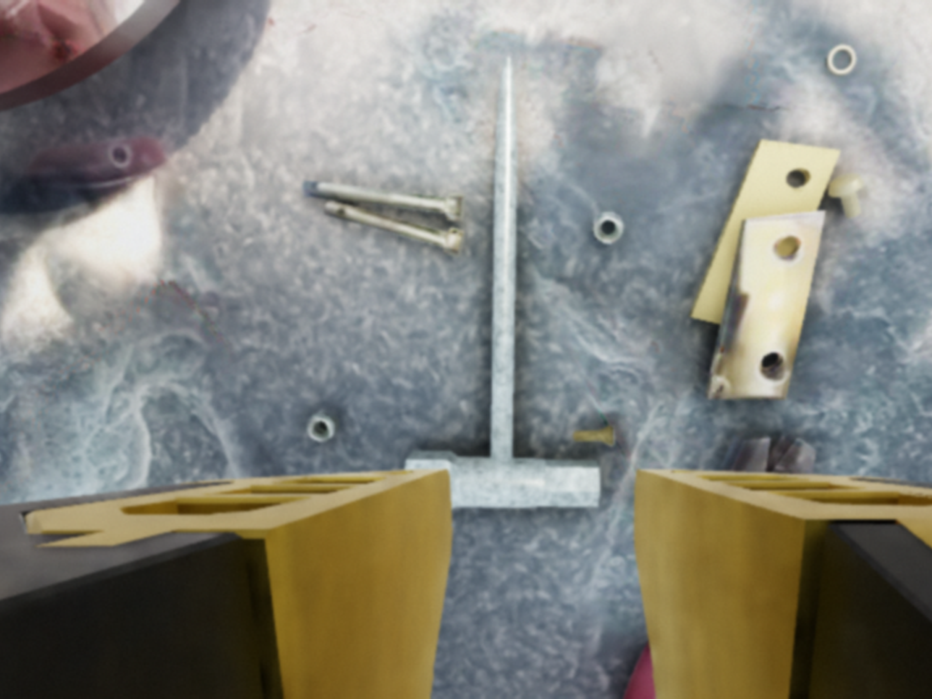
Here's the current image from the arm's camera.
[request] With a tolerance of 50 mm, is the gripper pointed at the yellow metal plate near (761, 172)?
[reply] Nope
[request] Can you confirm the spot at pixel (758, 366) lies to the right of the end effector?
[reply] Yep
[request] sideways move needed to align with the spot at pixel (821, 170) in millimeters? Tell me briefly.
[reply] From here, 95 mm to the right.
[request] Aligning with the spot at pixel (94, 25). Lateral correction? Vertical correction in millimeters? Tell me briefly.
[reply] Shift it 118 mm to the left and 97 mm up.
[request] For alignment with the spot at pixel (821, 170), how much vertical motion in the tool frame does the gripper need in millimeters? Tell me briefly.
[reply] Go 65 mm up.
